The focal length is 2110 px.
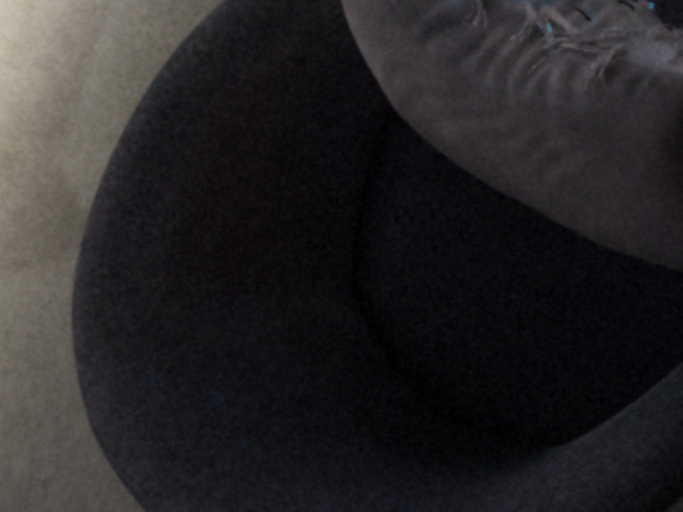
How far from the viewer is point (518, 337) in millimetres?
2306

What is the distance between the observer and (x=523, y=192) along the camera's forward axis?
208.4 centimetres

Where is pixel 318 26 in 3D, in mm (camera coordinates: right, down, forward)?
(-24, -240, 2212)

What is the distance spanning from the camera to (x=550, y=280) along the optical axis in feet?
7.50

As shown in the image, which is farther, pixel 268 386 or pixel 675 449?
pixel 268 386

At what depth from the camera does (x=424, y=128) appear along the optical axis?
2.11 m

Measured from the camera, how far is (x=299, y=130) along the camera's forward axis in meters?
2.25

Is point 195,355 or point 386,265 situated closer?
point 195,355

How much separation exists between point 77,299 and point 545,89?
548mm

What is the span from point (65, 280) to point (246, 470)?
104.2 cm

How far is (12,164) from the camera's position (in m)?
3.09

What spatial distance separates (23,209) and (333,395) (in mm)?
997

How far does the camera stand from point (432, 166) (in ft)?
7.71

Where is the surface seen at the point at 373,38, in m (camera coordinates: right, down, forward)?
(0.030, -0.209, 2.025)

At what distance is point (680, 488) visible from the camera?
1935 millimetres

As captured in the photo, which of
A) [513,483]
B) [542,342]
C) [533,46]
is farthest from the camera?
[542,342]

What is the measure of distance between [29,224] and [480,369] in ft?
3.20
